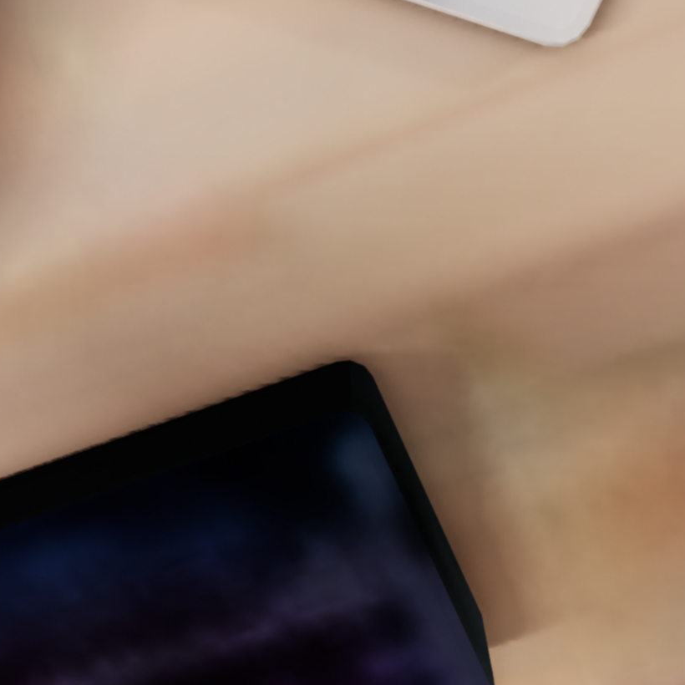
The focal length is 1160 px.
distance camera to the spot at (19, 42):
19.9cm.
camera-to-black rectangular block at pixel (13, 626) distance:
20.8cm.
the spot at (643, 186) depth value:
20.7cm.
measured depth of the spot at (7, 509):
20.7cm.
